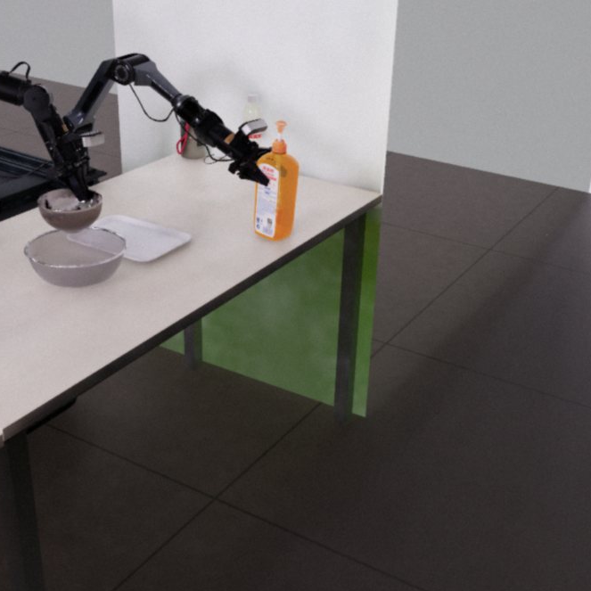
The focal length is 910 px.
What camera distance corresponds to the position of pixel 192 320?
1916mm

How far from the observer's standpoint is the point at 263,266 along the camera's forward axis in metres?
2.116

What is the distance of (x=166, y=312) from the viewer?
6.228ft

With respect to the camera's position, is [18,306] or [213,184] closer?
[18,306]

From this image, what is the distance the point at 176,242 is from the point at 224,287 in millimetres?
270

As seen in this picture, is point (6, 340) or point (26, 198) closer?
point (6, 340)

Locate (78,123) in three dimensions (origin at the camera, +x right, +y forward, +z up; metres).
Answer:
(-0.578, 2.444, 0.459)

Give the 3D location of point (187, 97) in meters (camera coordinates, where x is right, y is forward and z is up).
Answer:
(-0.269, 2.279, 0.493)

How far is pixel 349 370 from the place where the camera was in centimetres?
278.9

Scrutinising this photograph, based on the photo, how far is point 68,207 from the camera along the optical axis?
6.617ft

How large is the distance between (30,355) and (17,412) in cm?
19.3

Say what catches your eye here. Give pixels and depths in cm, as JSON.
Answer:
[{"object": "large transparent grey bowl", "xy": [74, 269], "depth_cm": 191.0}, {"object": "orange soap bottle", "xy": [276, 220], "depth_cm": 222.1}, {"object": "small shiny bowl", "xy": [66, 203], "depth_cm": 201.7}]

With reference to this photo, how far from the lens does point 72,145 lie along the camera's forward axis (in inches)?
77.95

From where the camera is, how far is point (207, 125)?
7.425ft

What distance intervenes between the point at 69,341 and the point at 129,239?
50.5cm

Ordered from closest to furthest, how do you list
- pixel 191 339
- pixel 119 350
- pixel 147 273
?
pixel 119 350 < pixel 147 273 < pixel 191 339

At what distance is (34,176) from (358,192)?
918mm

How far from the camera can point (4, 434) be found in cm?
151.9
